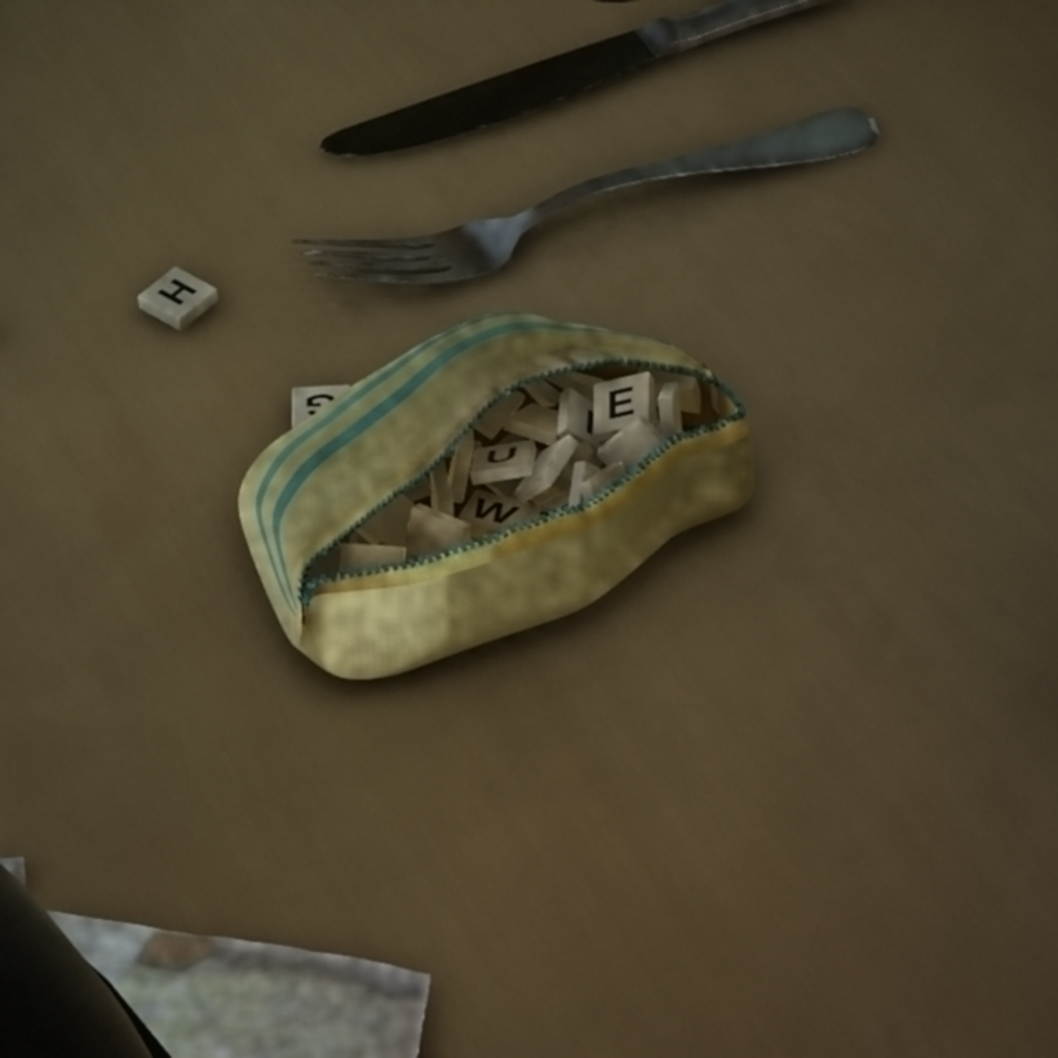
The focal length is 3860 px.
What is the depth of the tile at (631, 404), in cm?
118.3
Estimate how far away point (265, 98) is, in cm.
134.6
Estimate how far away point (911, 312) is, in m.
1.260
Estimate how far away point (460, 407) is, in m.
1.178
